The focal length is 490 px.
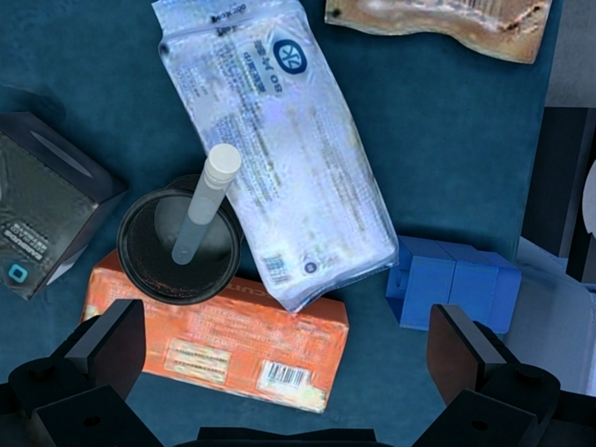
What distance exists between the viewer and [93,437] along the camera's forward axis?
0.241 ft

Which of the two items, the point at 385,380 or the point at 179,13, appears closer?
the point at 179,13

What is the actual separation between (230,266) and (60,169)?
149 mm

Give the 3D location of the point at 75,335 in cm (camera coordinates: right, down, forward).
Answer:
(-5.7, 2.9, 12.6)

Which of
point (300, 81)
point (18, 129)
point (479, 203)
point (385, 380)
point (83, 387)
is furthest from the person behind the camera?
point (385, 380)

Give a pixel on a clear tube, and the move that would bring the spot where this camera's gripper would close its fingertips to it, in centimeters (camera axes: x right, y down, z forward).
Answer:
[208, 202], offset (-5.4, -4.4, 15.8)

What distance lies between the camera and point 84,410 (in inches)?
3.15

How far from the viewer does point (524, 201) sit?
452mm

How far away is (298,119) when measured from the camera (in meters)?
0.351

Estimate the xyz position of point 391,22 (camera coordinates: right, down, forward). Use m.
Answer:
(0.077, -0.165, 0.403)

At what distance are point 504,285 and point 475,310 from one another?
31 mm

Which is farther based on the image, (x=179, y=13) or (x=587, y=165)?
(x=587, y=165)

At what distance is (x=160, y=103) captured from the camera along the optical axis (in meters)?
0.425

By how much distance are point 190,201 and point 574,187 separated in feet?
1.157

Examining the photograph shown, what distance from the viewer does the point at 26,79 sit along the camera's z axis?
0.417 meters

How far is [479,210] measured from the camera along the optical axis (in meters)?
0.453

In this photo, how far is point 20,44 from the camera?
1.348ft
